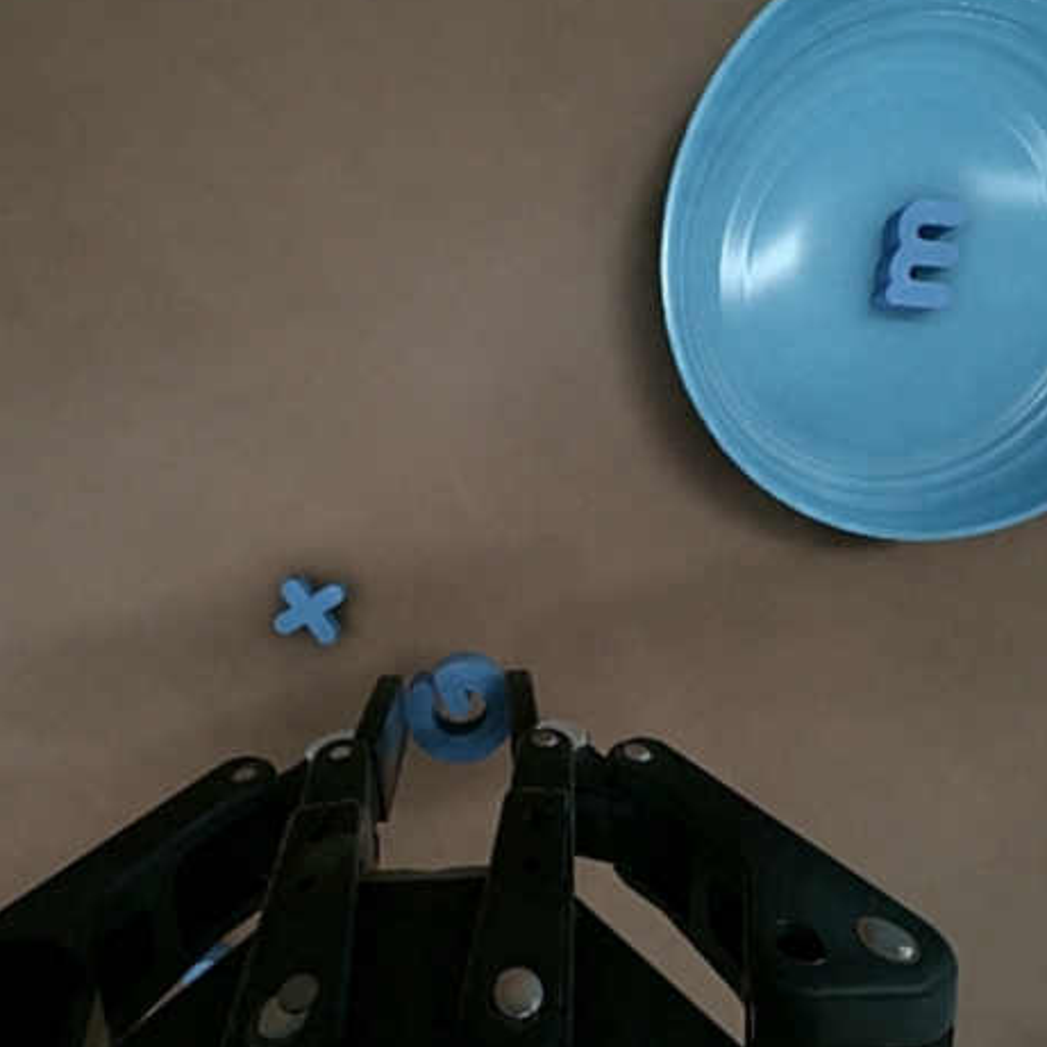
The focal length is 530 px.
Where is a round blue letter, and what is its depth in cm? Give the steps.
Position in the image: (423, 723)
Endpoints: (457, 651), (457, 763)
Apparent span = 763 - 651 = 112 px
Actual span ≈ 3.3 cm
Depth = focal length · actual span / apparent span = 530 · 3.3 / 112 = 15.6 cm
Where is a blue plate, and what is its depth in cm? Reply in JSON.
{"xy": [966, 73], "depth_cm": 19.0}
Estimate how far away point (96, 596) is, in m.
0.215
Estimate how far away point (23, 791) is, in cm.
22.6
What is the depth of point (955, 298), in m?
0.199
